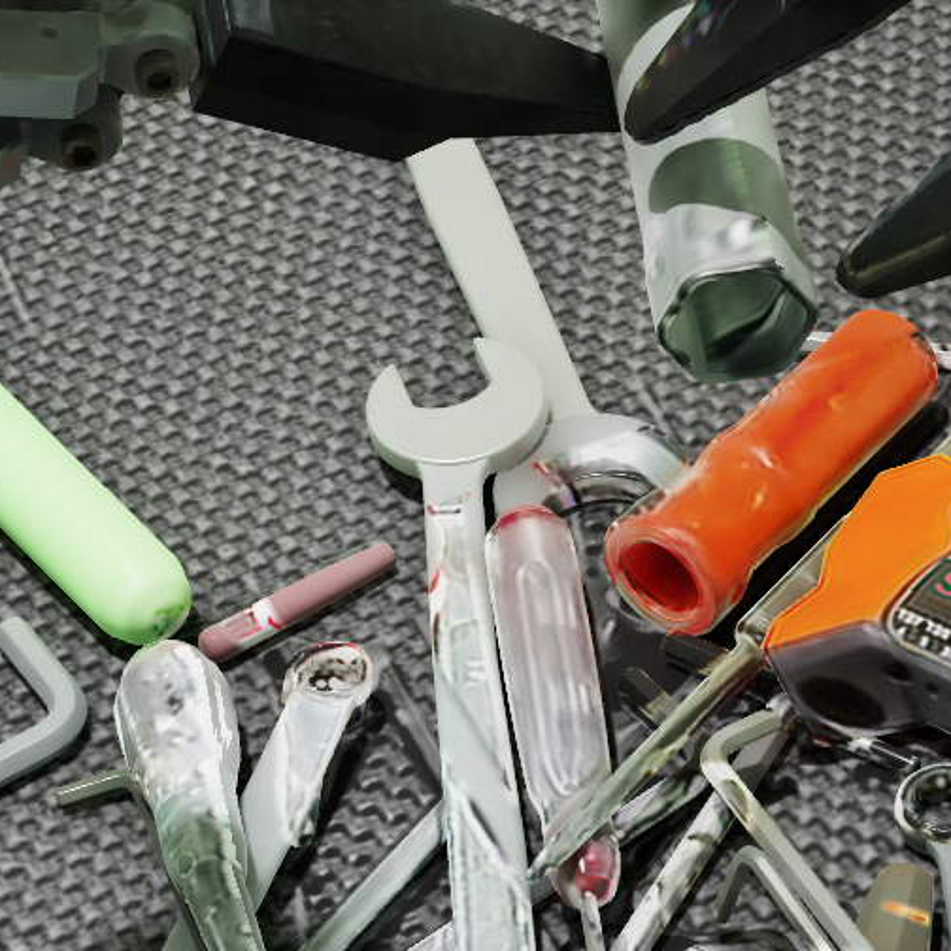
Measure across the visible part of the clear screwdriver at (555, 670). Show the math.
True size ≈ 1.5 cm
Endpoints: (505, 679), (596, 663)
Size in pixels = sqrt((596 - 505)^2 + (679 - 663)^2) = 92 px
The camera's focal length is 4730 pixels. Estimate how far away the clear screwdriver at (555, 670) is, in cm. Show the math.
Depth = focal length * true size / size in pixels = 4730 * 1.5 / 92 = 77.1 cm
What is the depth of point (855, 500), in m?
0.80
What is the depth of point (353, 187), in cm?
88.0
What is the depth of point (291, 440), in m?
0.83
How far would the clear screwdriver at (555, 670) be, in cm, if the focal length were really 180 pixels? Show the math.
Depth = focal length * true size / size in pixels = 180 * 1.5 / 92 = 2.9 cm
